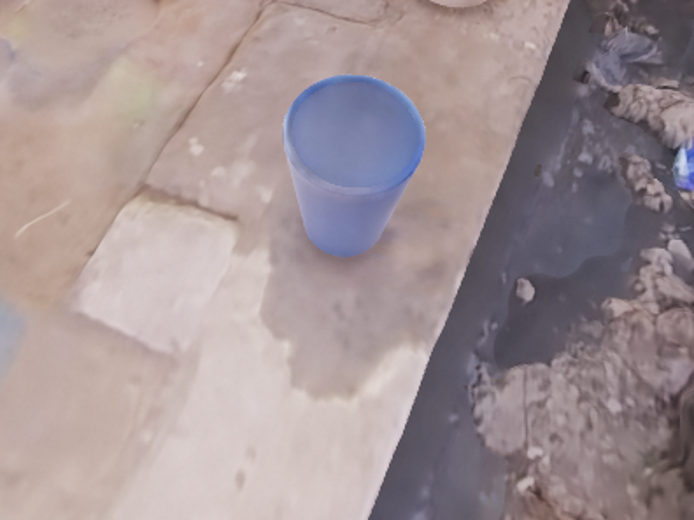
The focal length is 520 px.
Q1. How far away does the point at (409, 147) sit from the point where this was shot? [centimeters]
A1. 27.7

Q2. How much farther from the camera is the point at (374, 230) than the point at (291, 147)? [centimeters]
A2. 5.5

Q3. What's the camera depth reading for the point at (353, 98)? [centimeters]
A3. 28.7

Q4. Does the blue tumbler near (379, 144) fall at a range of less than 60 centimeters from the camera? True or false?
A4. true

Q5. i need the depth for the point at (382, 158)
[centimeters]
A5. 27.4

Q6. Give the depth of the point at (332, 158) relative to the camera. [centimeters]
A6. 27.2

